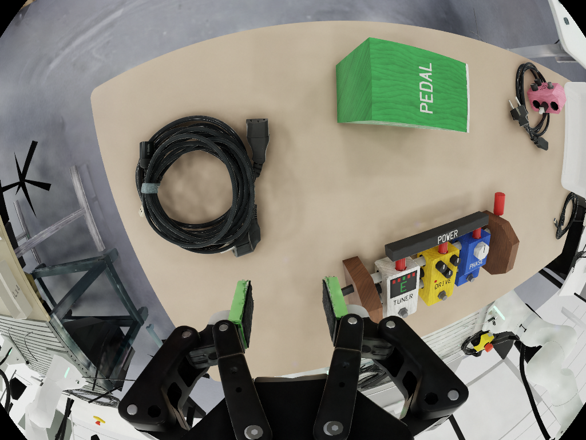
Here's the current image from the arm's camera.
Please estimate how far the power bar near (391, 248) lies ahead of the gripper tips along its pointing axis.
Around 12.1 cm
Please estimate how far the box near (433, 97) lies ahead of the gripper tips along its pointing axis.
Around 6.3 cm
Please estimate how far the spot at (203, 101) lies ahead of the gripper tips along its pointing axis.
Around 15.3 cm
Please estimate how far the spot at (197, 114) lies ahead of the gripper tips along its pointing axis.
Around 15.2 cm
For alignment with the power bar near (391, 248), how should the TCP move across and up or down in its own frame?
Right 13.7 cm and down 3.9 cm
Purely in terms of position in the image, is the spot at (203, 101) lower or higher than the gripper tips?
Higher
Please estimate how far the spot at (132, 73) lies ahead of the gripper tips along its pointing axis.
Around 14.7 cm
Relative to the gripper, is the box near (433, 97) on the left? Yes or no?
No
